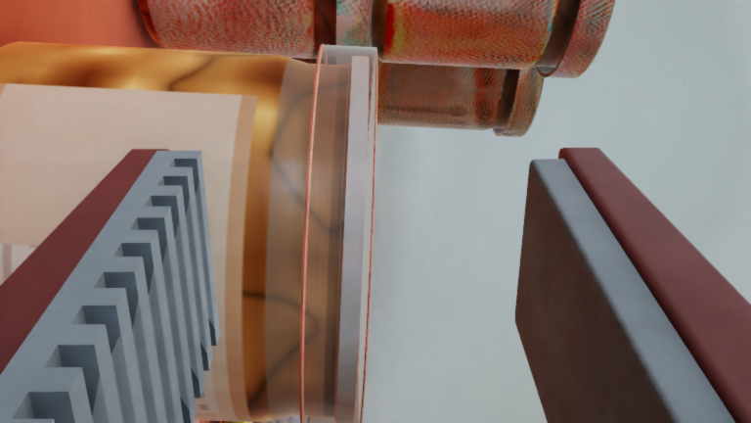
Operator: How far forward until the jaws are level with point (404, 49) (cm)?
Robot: 21.1 cm
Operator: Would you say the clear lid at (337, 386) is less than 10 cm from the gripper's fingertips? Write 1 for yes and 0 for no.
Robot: 1
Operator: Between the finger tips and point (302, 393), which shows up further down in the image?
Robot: point (302, 393)
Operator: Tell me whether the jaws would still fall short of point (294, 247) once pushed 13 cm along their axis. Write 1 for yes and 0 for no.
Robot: 0
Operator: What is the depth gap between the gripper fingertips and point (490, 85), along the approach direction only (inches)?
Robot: 11.0 in
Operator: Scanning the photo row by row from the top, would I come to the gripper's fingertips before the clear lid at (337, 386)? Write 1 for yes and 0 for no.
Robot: 1
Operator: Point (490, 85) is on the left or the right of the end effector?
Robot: right
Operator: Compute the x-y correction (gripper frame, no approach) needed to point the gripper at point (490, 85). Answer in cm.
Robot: right by 5.8 cm, down by 6.4 cm
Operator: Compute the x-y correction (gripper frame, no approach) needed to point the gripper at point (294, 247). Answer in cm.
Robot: left by 1.3 cm, down by 2.9 cm
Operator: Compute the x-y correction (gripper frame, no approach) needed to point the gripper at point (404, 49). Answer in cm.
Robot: right by 1.4 cm, down by 3.1 cm
